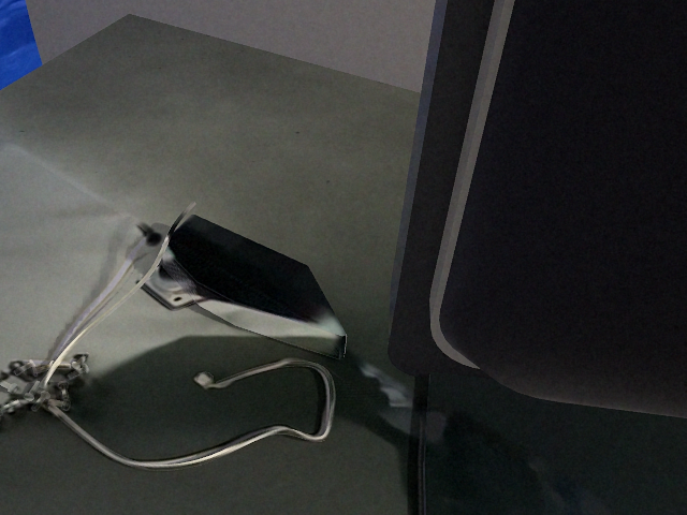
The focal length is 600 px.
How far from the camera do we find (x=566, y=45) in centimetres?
23.1

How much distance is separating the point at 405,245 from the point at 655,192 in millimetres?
182

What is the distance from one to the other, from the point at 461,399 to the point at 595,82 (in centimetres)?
27.8

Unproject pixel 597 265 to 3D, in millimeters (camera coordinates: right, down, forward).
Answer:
(108, 3, 257)

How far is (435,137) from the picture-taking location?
335 mm

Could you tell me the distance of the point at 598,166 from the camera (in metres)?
0.24

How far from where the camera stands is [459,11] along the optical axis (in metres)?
0.29

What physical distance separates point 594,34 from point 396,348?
0.913ft

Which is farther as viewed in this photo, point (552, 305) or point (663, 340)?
point (552, 305)

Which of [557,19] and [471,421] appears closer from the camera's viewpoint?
[557,19]

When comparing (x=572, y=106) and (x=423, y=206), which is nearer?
(x=572, y=106)

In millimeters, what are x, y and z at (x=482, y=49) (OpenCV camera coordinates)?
(69, -104, 302)

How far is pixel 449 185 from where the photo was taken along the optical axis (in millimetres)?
354

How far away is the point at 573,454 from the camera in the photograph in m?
0.42

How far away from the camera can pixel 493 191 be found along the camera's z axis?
0.29 m

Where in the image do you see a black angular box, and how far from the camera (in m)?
[189, 270], 0.500 m

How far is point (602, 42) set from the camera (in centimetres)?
22.0

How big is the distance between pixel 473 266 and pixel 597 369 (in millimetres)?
79
